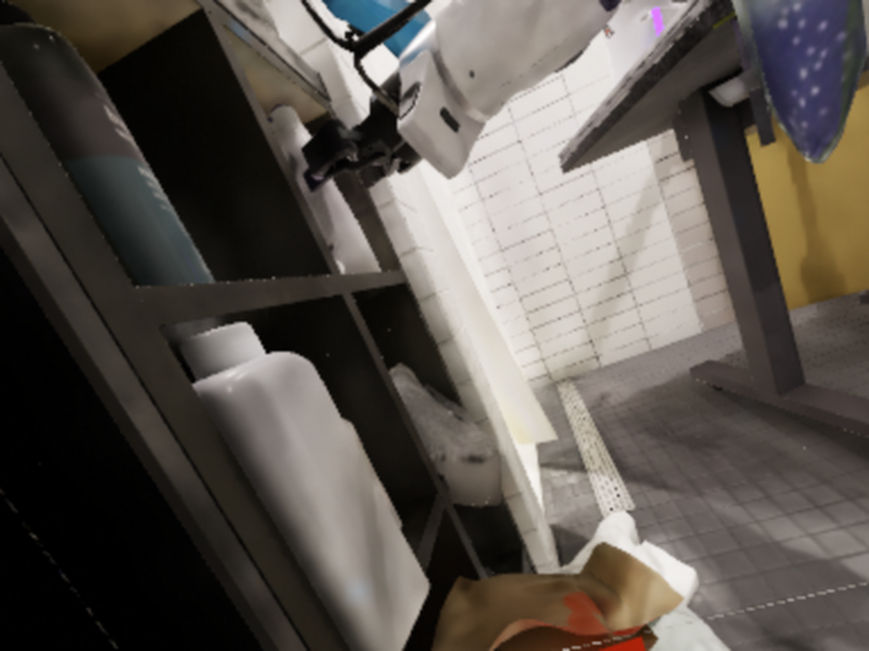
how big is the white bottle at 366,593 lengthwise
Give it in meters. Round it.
0.19 m, roughly.
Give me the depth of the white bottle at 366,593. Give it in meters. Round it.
Around 0.21 m.
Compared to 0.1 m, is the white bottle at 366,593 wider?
no
